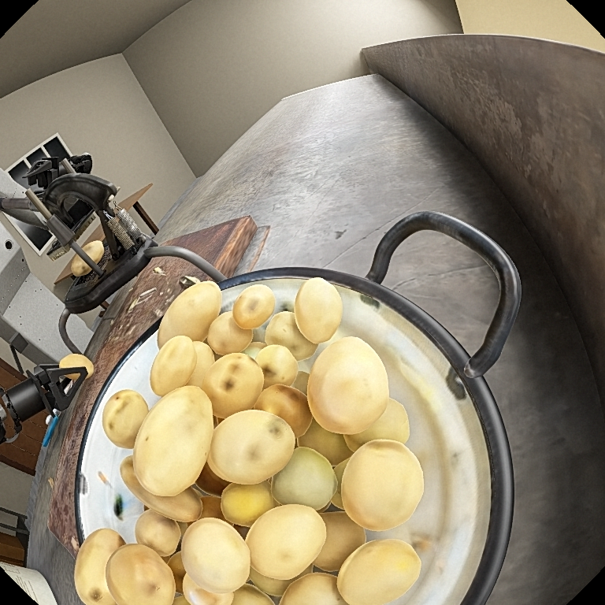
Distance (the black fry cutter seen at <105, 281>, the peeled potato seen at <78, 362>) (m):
0.15
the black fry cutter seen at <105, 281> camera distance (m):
0.36
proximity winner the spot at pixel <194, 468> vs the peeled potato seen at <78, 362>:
spot at pixel <194, 468>
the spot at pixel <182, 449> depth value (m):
0.15
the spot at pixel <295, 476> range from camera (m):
0.17
